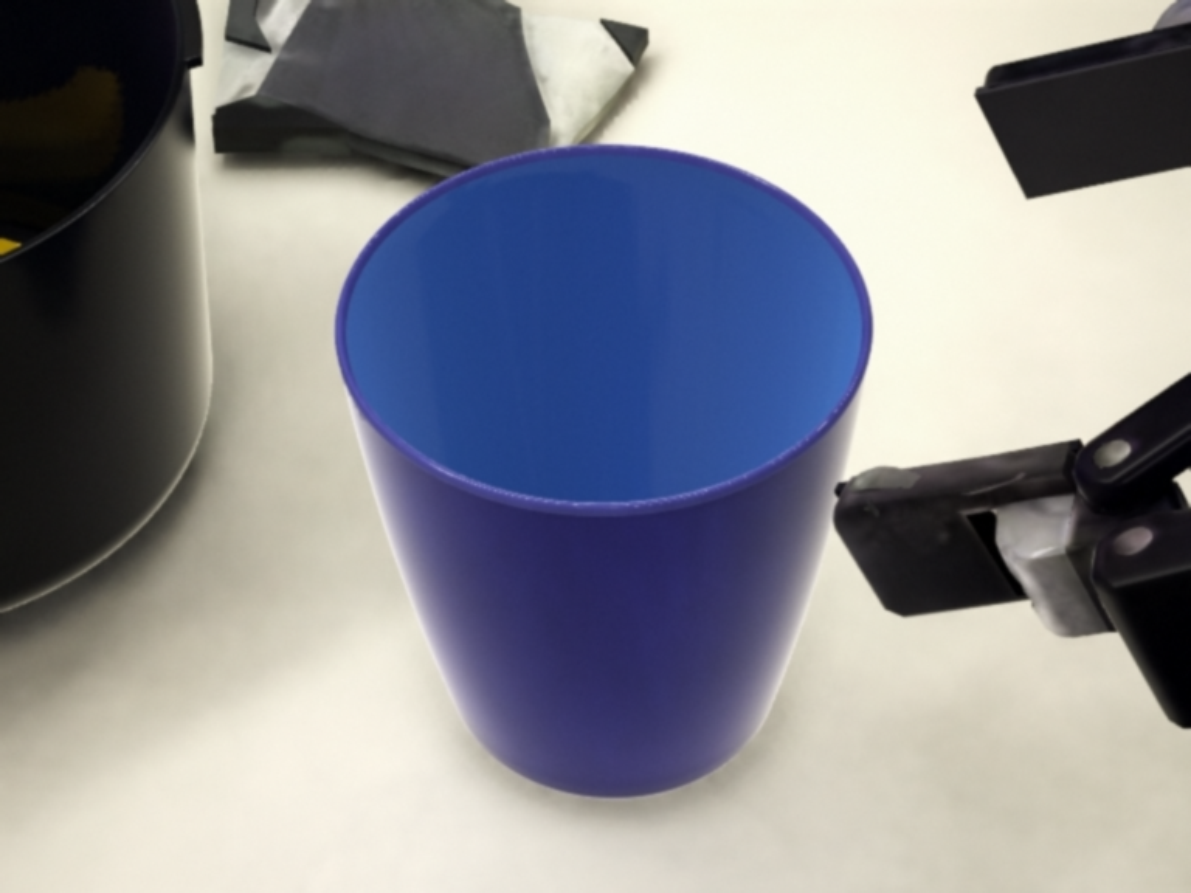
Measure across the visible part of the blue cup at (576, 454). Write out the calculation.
True size ≈ 9.7 cm
Endpoints: (507, 768), (645, 145)
Size in the image = √((645 − 507)² + (768 − 145)²) = 638 px
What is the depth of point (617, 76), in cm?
72.9
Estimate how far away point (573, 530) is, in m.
0.547
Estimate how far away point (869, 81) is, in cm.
73.3
